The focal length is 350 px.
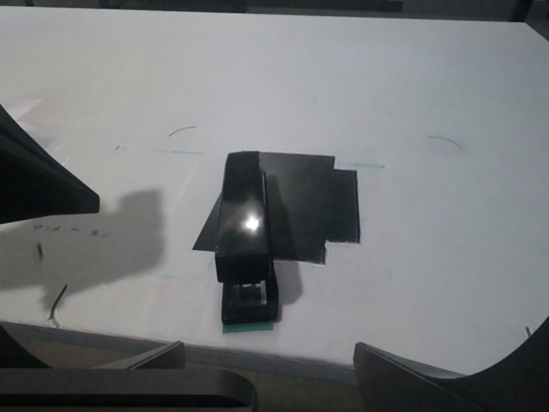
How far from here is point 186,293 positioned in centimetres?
27.1

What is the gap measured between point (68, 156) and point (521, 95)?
1.987 feet

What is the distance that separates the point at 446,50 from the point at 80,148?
620mm

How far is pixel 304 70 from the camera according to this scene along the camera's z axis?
0.579 m

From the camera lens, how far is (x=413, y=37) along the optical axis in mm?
689

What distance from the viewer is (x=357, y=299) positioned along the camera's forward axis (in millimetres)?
266

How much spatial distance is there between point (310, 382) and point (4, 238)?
0.826 meters

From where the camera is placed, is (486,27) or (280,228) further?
(486,27)

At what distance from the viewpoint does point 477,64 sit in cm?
59.1

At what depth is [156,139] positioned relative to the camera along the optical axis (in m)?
0.430

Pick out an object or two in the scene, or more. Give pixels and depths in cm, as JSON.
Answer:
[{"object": "black stapler", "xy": [244, 307], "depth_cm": 25.1}]

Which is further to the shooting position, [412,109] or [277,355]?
[412,109]

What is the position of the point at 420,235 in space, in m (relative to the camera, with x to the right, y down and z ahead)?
(0.129, 0.026, 0.313)

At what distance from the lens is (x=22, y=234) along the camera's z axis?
31.7 cm

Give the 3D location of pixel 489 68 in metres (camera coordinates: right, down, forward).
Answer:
(0.350, -0.223, 0.578)

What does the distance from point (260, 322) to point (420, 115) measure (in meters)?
0.358

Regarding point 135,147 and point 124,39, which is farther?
point 124,39

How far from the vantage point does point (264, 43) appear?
671mm
